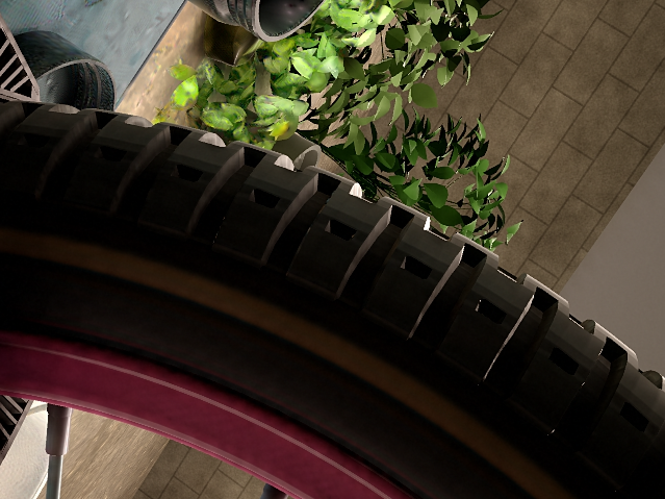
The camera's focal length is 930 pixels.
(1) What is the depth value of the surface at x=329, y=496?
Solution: 155 mm
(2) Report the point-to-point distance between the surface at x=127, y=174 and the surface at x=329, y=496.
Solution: 62 mm
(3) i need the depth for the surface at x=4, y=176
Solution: 153 mm
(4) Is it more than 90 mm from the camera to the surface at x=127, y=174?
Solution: Yes
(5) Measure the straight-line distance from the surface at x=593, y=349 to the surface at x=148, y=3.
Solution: 350 mm
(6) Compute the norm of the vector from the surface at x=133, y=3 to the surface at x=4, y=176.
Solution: 302 mm
